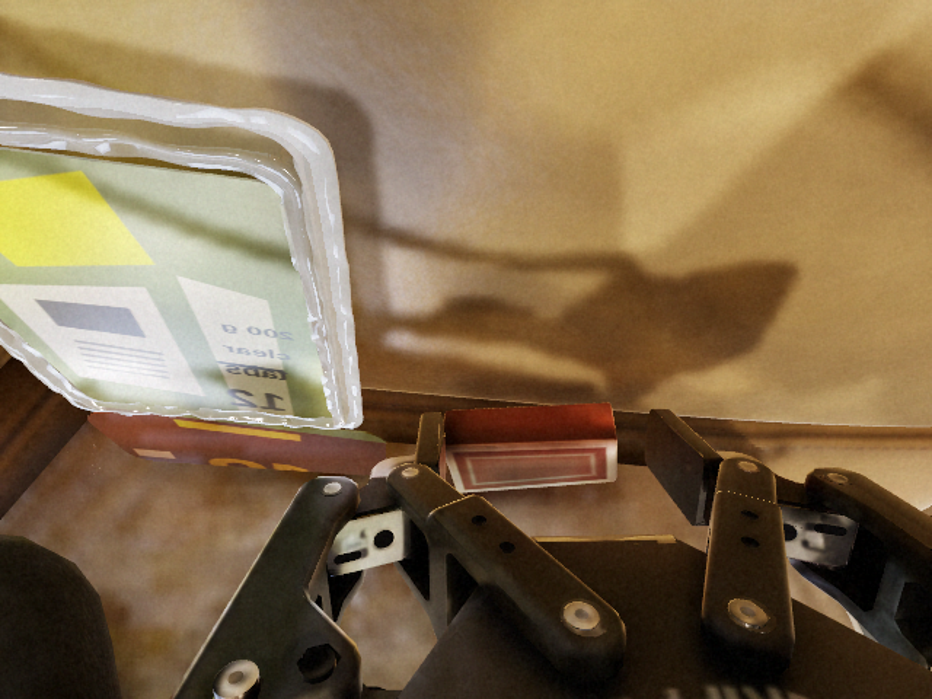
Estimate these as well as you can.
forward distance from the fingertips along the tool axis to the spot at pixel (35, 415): 0.029 metres.
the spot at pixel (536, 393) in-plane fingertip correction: 0.001 metres left / 0.009 metres up.
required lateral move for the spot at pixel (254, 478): Left.
